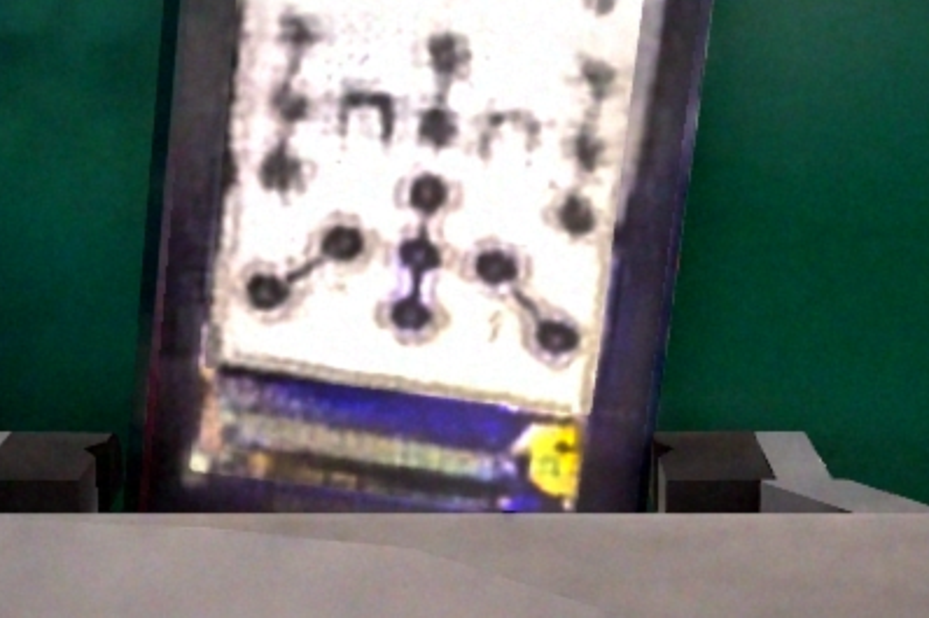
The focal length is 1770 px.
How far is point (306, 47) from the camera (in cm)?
16.0
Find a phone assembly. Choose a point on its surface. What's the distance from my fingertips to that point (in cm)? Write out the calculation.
Where the fingertips would meet: pixel (386, 503), depth ≈ 17.2 cm
Phone assembly: pixel (505, 260), depth ≈ 16.2 cm
Ahead = object depth - fingertip depth = 16.2 - 17.2 = -1.0 cm
Right of the fingertips ≈ 1.1 cm
Down from the fingertips ≈ -2.4 cm
Distance = √(ahead² + right² + down²) = √((-1.0)² + 1.1² + (-2.4)²) = 2.8 cm
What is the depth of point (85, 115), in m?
0.205
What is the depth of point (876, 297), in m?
0.207
